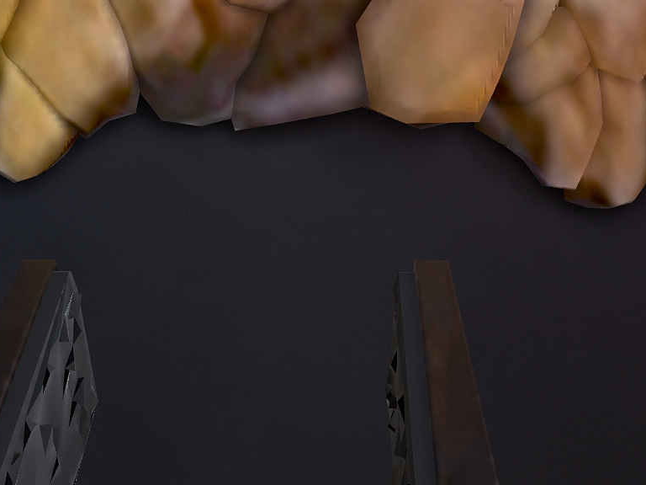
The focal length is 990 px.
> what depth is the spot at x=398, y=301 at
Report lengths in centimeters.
Around 11.4 cm.
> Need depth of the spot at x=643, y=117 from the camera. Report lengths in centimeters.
26.9 cm or so.
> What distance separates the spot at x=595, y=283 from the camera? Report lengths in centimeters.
27.8 cm or so.
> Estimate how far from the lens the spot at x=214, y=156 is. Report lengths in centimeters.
Roughly 28.3 cm from the viewpoint.
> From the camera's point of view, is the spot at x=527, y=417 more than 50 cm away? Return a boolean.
false
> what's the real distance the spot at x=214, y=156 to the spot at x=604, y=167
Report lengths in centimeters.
Straight line: 10.9 cm.
